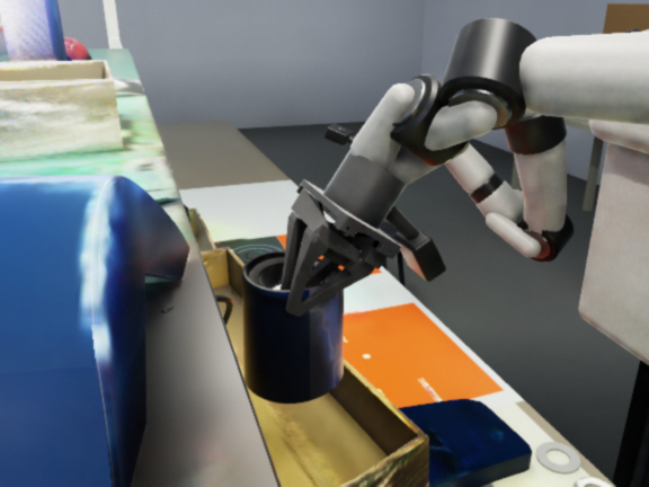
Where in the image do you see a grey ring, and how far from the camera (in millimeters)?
[542,455], 780 millimeters

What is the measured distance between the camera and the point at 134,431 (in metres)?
0.208

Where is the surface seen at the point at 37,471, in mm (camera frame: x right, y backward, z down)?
(-86, -182, 68)

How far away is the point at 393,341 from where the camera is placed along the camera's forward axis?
1.066 m

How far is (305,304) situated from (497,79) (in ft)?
0.789

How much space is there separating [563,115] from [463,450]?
0.506m

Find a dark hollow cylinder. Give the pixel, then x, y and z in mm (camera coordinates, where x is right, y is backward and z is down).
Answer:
(287,339), at (-32, -523, 85)

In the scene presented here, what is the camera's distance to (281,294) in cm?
50.5

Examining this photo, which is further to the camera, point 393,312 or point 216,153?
point 216,153

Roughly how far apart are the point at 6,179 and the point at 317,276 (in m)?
0.319

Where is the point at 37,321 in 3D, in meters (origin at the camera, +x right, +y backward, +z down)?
(-0.091, -0.194, 0.025)

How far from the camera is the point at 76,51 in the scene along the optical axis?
1.194 metres

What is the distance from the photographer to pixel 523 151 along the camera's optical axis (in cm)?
86.5

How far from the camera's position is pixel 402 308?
1181mm

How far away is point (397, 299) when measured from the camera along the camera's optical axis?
3.995 feet

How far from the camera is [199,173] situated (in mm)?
2134

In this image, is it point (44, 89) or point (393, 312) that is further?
point (393, 312)

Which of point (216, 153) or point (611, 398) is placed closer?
point (611, 398)

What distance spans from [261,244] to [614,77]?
3.931 feet
